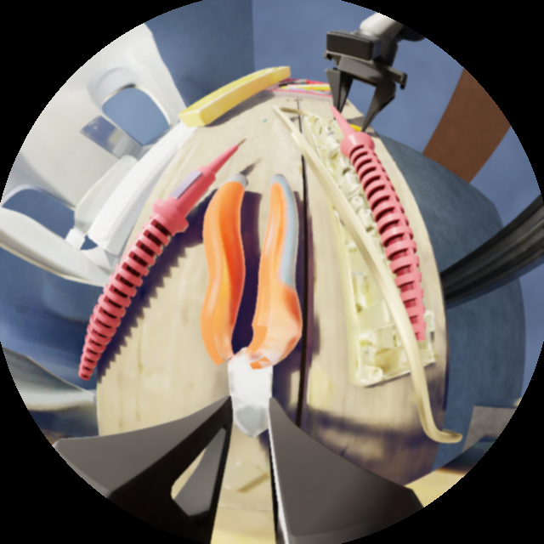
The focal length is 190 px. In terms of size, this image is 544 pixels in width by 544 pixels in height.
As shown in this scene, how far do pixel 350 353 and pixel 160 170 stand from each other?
313 millimetres

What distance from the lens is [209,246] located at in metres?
0.100

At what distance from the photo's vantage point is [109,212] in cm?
17.9

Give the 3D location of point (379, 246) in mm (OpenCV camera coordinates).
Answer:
(64, -16, 103)

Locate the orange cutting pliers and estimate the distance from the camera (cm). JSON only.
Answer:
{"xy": [254, 392], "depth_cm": 7.9}

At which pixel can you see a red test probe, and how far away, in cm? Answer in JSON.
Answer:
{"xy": [384, 214], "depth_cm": 9.6}

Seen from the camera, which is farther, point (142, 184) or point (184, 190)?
point (142, 184)

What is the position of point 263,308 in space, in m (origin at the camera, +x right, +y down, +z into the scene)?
(-0.004, 0.017, 0.088)

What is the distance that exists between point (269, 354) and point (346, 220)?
2.75 inches

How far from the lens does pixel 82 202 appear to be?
16.5 cm

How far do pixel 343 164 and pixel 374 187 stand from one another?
0.046m

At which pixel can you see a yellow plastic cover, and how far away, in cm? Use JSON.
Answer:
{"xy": [247, 87], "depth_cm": 20.4}

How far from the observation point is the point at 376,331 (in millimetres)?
100

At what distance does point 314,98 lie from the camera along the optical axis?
0.244 meters

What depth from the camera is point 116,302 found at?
9.1cm

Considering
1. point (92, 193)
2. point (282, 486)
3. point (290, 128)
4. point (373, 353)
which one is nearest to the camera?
point (282, 486)

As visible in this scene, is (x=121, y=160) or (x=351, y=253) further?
(x=121, y=160)

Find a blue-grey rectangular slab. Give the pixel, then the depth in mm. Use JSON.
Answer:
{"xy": [121, 144], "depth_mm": 236}

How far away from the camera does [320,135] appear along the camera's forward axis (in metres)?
0.180

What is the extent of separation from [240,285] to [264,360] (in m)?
0.039

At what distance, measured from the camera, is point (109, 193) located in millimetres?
197
